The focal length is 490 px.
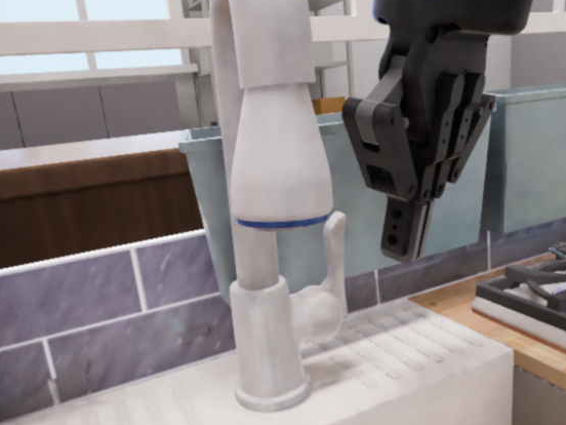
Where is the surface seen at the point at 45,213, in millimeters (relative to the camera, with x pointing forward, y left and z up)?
(433, 205, -1)

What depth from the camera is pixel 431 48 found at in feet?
0.740

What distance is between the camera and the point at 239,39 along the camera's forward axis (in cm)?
16.1

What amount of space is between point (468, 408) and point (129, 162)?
335mm

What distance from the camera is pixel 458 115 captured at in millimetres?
260

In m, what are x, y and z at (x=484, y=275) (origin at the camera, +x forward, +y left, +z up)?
(0.469, -0.194, -0.061)

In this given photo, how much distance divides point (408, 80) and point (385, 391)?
0.609 feet

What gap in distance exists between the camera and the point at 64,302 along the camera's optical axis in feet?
1.029

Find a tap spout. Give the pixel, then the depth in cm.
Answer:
[260,126], 15.9 cm

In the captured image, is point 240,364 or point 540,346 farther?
point 540,346

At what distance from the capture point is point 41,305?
0.308 metres

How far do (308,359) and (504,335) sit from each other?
0.476ft

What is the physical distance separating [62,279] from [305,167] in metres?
0.219

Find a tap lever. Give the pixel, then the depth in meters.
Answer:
(333, 310), 0.307 meters

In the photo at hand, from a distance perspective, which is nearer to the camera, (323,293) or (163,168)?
(323,293)

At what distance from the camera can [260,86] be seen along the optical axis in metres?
0.160

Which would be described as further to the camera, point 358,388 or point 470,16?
point 358,388

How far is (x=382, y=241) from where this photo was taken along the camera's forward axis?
0.285 metres

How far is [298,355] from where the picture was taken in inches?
11.93
